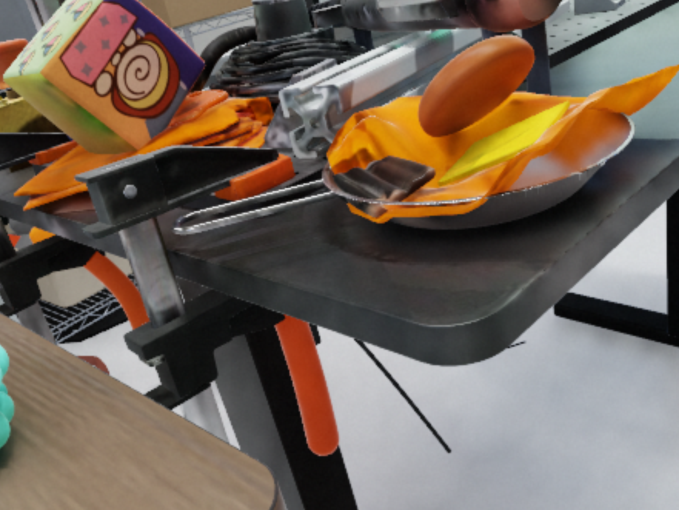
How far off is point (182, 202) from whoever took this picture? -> 321 mm
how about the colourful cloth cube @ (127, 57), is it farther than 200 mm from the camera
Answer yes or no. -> yes
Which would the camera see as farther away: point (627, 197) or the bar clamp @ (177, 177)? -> the bar clamp @ (177, 177)
